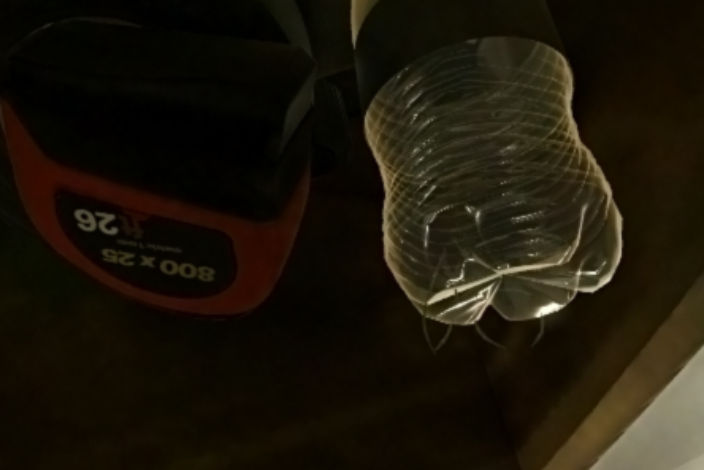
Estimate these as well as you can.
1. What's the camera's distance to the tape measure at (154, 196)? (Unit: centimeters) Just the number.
13.0
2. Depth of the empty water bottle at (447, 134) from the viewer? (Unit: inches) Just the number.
5.3
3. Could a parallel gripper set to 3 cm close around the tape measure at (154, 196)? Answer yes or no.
No.
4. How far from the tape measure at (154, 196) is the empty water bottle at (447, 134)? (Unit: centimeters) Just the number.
7.6
